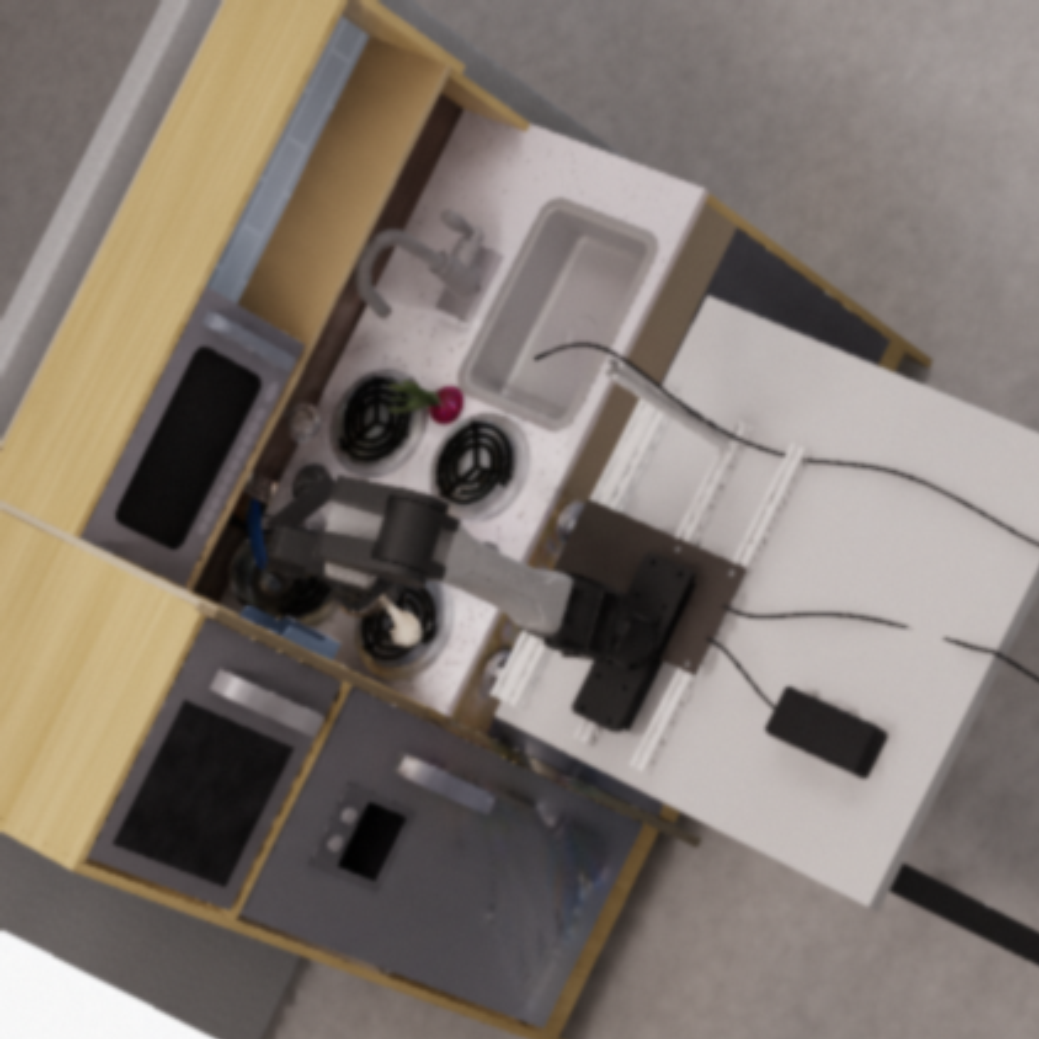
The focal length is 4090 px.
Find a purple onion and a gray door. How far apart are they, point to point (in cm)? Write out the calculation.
Purple onion: at (441, 400), depth ≈ 485.0 cm
Gray door: at (503, 897), depth ≈ 497.6 cm
Difference across the image ≈ 60.3 cm
Depth difference = 497.6 - 485.0 = 12.6 cm
Total distance = √(difference across the image² + depth difference²) = √(60.3² + 12.6²) = 61.6 cm
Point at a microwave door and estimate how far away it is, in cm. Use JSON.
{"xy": [134, 510], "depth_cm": 456.7}
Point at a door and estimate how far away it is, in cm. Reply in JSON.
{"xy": [185, 779], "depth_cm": 444.7}
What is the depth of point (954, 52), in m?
5.409
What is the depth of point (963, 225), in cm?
532.3
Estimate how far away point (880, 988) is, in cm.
505.5
